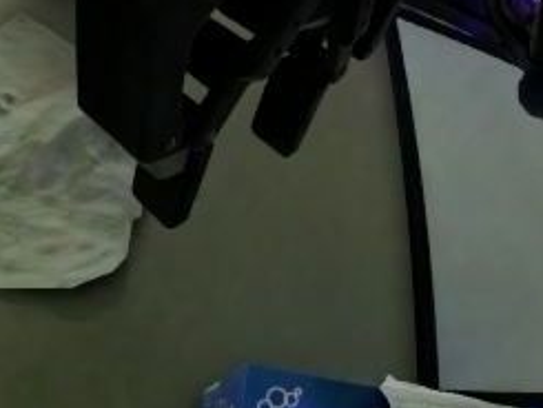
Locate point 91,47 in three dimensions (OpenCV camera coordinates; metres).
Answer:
(-0.040, -0.036, 0.116)

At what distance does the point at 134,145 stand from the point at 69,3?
1.265 ft

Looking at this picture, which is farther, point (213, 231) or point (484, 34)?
point (484, 34)

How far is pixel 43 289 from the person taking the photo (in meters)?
0.33

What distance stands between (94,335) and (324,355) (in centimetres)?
16.0

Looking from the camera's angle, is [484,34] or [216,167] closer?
[216,167]

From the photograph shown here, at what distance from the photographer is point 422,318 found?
40.6cm

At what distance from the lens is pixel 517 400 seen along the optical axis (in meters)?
0.40

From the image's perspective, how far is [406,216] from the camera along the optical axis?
462 mm

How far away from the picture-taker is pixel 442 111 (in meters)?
0.52

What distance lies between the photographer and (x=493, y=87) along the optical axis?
58.1cm

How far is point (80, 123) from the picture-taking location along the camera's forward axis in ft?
1.23

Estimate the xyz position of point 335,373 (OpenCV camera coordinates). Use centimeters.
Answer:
(4.6, 11.9, 37.4)

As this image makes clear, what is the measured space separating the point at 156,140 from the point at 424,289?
332mm

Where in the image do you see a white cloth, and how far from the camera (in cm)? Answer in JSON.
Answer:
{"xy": [52, 189], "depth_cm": 36.0}

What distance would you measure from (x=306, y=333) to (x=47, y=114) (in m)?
0.24

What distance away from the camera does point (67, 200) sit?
0.36m
